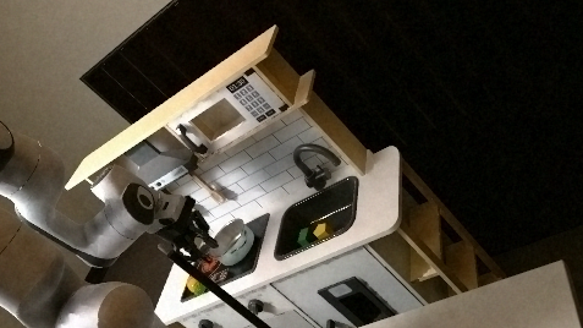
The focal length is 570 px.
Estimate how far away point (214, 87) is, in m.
1.214
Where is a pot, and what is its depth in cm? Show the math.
Pixel: (230, 245)
Edges: (216, 258), (248, 227)
Span in pixels = √((248 − 216)² + (258 − 227)²) = 45 px
True span ≈ 11.0 cm
Distance from the camera = focal length × true span ÷ span in pixels = 570 × 11.0 ÷ 45 = 139.3 cm
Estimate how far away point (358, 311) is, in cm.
136.1
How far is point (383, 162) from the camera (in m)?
1.330
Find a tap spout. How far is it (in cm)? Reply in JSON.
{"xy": [302, 165], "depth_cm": 139.6}
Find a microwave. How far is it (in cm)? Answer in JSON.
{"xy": [209, 124], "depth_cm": 129.6}
